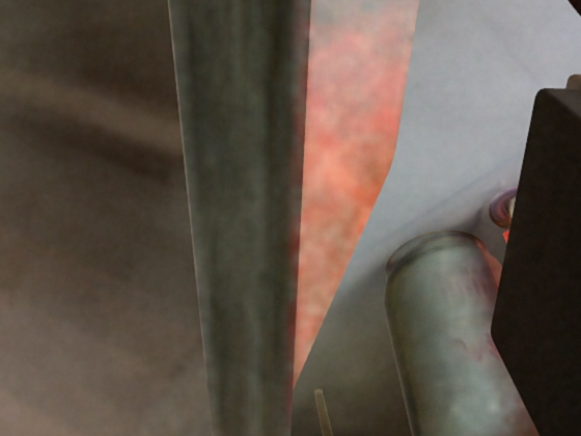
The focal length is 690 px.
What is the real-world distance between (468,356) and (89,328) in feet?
4.26

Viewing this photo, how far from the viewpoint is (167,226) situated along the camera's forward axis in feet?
0.84

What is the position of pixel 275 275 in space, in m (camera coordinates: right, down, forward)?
(-0.002, 0.006, 0.073)

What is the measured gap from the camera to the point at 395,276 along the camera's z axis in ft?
5.49

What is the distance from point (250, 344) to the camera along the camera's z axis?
8.5cm

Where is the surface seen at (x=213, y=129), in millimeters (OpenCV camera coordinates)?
(-7, -8, 64)

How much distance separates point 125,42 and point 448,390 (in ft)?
4.16

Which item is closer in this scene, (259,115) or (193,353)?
(259,115)

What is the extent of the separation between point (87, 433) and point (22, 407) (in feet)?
0.08

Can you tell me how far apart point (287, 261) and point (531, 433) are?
1424 mm

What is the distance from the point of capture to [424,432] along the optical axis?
1.43 metres

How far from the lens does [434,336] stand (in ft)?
4.91

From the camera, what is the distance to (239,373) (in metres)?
0.09

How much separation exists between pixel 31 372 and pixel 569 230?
0.20 meters

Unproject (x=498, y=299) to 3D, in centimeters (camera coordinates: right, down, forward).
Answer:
(2.0, 0.8, 6.7)

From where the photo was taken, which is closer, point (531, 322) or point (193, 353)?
point (531, 322)

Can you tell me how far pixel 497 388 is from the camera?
4.503ft

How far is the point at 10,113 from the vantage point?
302 mm

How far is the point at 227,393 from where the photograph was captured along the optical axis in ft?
0.31
